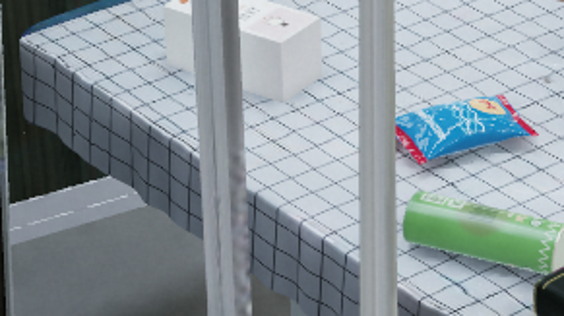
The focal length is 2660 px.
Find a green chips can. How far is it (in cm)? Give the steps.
Location: (539, 243)
Edges: (484, 259), (496, 207)
Apparent span = sqrt((496 - 484)^2 + (259 - 207)^2) = 53 px
Physical span ≈ 6.6 cm
Distance = focal length * physical span / apparent span = 2660 * 6.6 / 53 = 331.2 cm
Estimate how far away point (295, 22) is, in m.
3.64
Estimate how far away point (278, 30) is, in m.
3.62
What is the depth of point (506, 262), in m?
3.27
